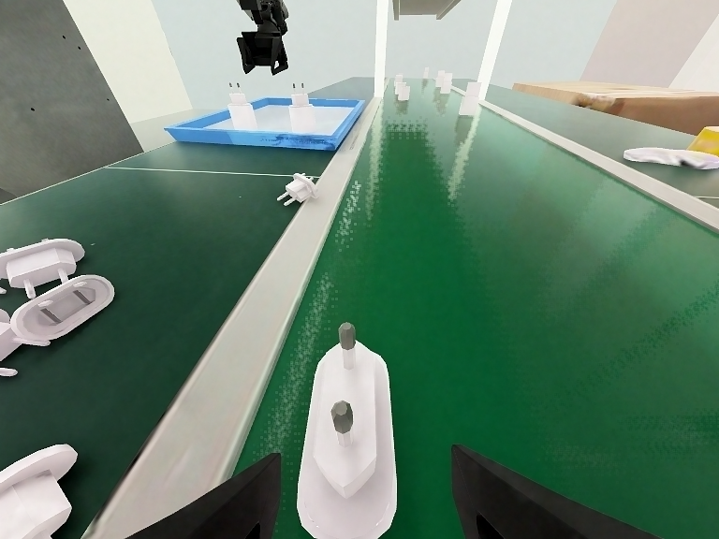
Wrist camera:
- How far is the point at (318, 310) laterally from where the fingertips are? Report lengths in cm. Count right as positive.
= -3.0
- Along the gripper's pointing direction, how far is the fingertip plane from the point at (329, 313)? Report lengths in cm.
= 9.4
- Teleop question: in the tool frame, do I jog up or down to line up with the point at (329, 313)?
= up
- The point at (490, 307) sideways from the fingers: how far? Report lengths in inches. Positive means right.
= 3.6
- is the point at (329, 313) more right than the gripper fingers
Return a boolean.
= false
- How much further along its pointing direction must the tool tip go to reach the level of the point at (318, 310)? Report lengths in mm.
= 96
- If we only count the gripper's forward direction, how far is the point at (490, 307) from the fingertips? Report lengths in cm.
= 10.0
